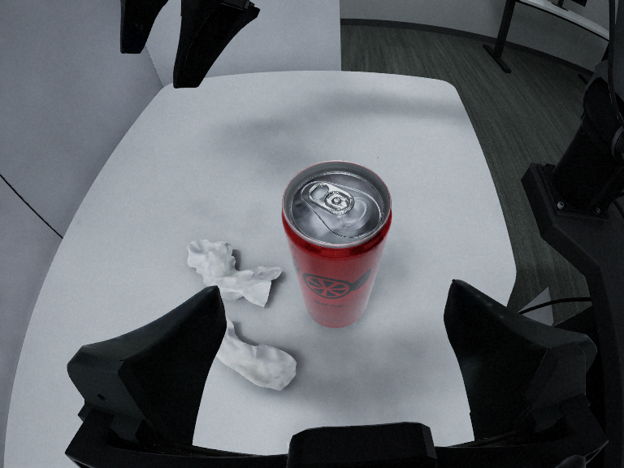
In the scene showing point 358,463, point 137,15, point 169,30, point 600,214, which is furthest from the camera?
point 169,30

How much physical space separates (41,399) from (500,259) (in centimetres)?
55.5

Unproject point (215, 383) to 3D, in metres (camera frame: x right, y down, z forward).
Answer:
(-0.085, 0.132, 0.230)

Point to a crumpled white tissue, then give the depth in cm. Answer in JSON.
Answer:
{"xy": [232, 349], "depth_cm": 22.0}

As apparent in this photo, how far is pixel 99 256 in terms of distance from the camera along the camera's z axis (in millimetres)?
309

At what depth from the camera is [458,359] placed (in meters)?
0.105

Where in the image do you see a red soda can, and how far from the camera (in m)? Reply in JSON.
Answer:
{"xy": [331, 238], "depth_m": 0.136}

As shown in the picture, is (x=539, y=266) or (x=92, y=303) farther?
(x=539, y=266)

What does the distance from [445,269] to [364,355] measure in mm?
118

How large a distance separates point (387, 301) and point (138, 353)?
9.09 inches

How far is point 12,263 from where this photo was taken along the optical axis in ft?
0.789

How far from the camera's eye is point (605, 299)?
8.47 inches

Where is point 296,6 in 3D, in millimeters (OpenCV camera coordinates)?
(-25, -377, 391)

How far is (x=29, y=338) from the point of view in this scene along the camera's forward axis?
24.8 cm

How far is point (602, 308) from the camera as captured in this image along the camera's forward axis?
218 millimetres

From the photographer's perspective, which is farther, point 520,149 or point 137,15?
point 520,149

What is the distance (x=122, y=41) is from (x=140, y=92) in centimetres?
35.9

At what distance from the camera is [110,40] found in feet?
1.158

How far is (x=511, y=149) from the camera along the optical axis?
4.662ft
